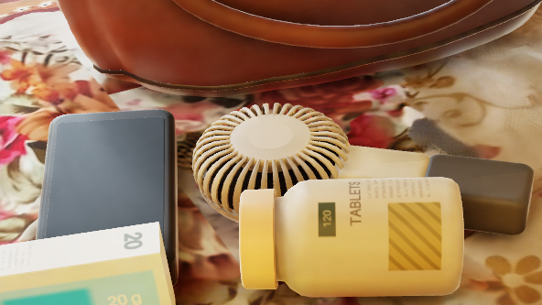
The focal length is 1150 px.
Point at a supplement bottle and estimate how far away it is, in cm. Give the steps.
Position in the image: (395, 255)
Edge pixels: (274, 238), (464, 235)
Apparent size = sqrt((464 - 274)^2 + (238 - 235)^2) = 190 px
Real size ≈ 8.7 cm
Distance = focal length * real size / apparent size = 1150 * 8.7 / 190 = 52.7 cm
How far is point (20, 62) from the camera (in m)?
0.734
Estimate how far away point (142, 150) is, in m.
0.625
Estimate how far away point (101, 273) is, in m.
0.527
